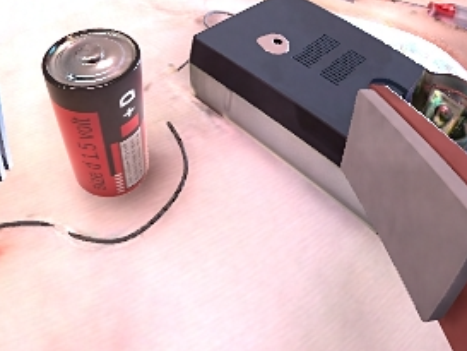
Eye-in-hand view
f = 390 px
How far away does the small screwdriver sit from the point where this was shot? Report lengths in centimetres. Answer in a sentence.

The scene depth at the small screwdriver is 24.5 centimetres.

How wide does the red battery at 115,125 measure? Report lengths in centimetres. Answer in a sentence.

In reality, the red battery at 115,125 is 2.9 centimetres wide.

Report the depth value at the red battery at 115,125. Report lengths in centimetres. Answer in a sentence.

The scene depth at the red battery at 115,125 is 12.1 centimetres.

